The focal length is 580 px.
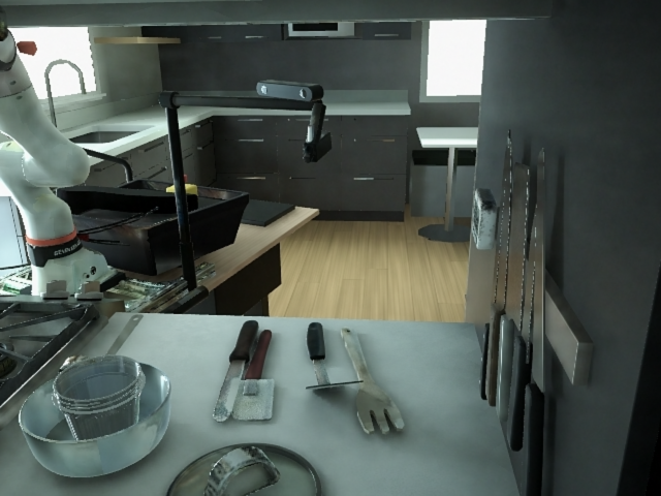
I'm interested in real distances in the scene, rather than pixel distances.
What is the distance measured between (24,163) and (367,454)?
1098 millimetres

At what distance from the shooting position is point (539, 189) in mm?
529

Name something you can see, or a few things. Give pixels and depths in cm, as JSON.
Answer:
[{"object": "knife", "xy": [521, 364], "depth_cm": 57.1}, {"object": "scraper", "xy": [259, 407], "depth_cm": 80.2}]

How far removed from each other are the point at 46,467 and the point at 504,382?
1.754ft

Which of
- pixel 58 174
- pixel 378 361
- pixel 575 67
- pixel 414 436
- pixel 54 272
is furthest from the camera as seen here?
pixel 54 272

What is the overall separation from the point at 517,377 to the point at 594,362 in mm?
161

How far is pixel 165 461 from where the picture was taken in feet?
2.323

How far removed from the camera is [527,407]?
53.5 centimetres

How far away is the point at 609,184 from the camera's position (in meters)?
0.400

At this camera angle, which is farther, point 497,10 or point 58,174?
point 58,174

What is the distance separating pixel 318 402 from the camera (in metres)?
0.821

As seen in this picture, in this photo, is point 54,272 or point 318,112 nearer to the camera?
point 318,112

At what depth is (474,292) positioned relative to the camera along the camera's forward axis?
1.045 meters

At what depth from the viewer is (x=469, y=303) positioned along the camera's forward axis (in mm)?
1112

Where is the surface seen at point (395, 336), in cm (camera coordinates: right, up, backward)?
(11.2, -15.3, -100.3)

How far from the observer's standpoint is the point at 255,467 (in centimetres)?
66.0

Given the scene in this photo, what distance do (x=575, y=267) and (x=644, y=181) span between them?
0.138 meters

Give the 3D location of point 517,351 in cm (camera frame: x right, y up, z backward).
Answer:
(18.6, -10.3, -57.5)
